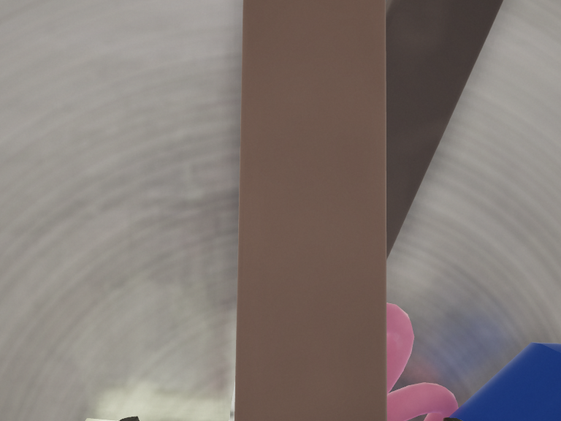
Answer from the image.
Question: From where this photo was taken, how far away is the point at (397, 75)? [millimeters] Answer in a sentence.
Answer: The distance from the camera to the point at (397, 75) is 84 mm.

Question: Let me know the depth of the point at (36, 404). [millimeters] Answer in a sentence.
Answer: Measured from the camera, the point at (36, 404) is 99 mm away.

Question: Distance of the point at (532, 384) from the lens? [millimeters] Answer in a sentence.
Answer: The point at (532, 384) has a depth from the camera of 89 mm.

